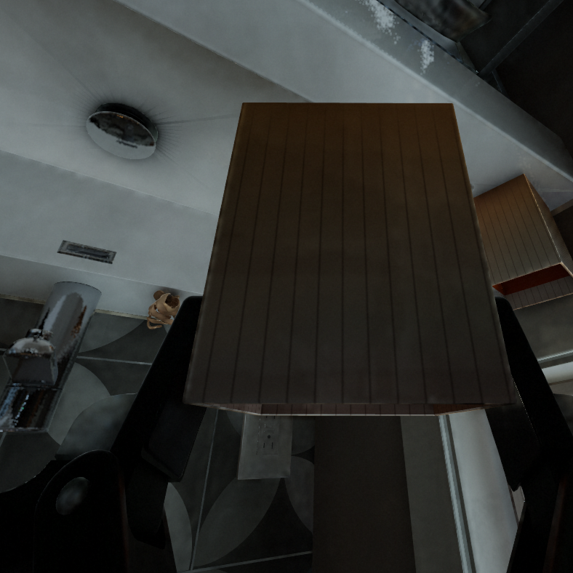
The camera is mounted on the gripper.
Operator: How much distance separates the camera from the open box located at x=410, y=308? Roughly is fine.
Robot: 8 cm
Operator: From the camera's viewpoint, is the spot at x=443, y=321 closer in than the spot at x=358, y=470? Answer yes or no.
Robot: yes
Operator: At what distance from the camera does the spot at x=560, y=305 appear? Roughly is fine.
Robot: 26 cm
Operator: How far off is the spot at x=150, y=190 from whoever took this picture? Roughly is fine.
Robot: 49 cm
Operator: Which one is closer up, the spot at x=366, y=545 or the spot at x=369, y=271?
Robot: the spot at x=369, y=271
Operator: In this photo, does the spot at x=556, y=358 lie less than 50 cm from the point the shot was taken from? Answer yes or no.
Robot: yes
